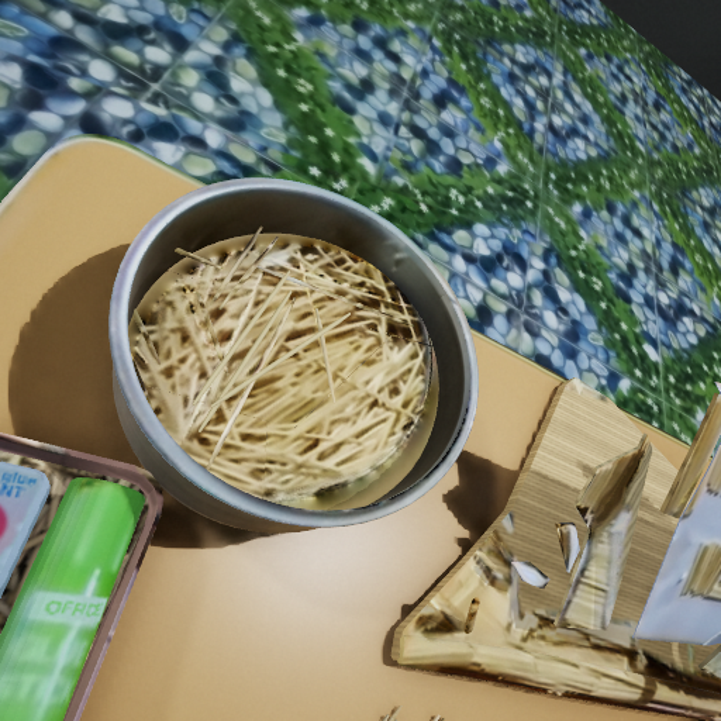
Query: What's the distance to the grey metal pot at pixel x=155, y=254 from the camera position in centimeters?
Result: 15.6
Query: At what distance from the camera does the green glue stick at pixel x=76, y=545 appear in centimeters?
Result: 11.9
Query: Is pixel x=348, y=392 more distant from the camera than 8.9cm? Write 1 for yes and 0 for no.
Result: 1
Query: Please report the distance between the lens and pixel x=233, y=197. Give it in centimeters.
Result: 16.8
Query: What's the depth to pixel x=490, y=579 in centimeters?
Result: 19.9
